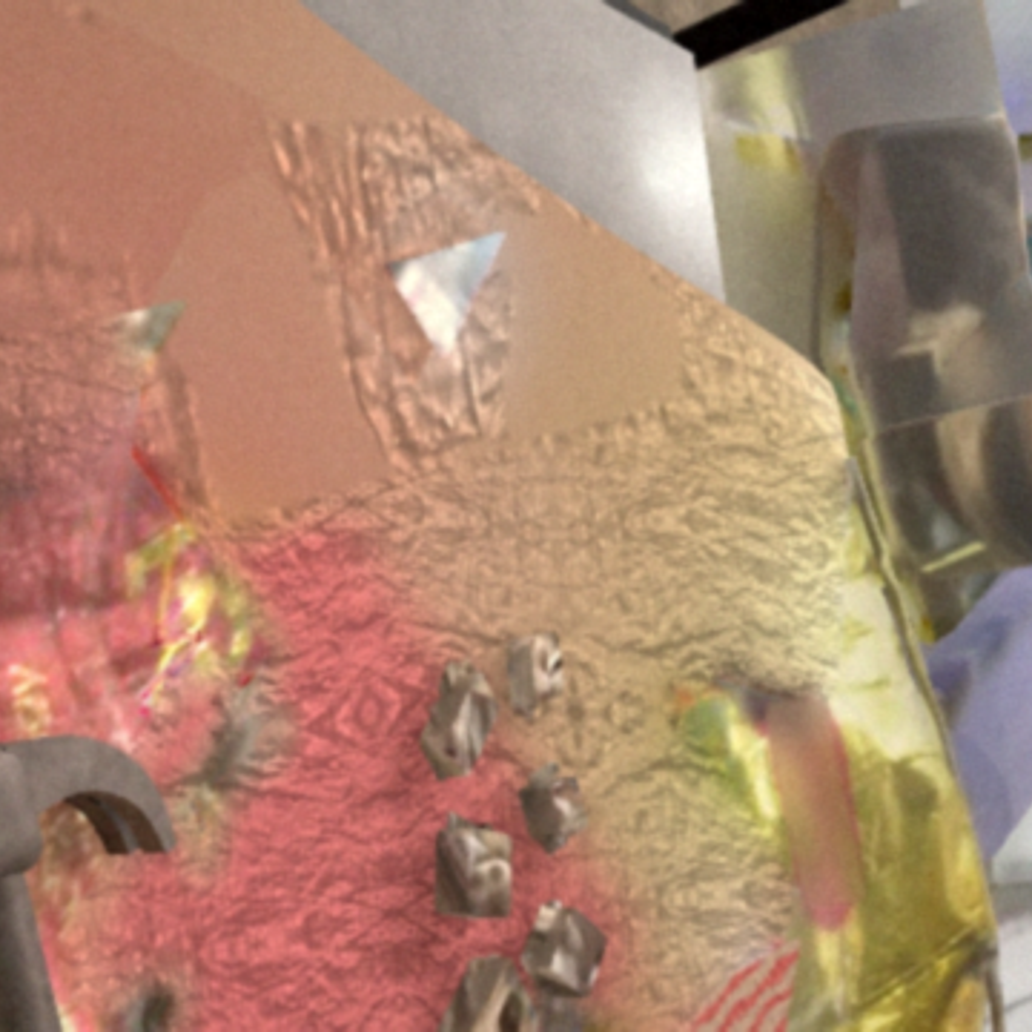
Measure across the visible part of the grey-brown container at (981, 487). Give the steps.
Actual size ≈ 8.5 cm
Opposite edges: (964, 410), (1000, 570)
Apparent size = sqrt((1000 - 964)^2 + (570 - 410)^2) = 164 px
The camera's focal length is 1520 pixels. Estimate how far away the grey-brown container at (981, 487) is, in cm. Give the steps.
Distance from the camera = focal length * actual size / apparent size = 1520 * 8.5 / 164 = 78.8 cm
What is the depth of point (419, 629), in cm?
52.9
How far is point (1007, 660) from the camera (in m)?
0.756
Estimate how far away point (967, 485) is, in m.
0.765
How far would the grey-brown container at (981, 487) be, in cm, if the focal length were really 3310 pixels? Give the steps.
Distance from the camera = focal length * actual size / apparent size = 3310 * 8.5 / 164 = 171.6 cm
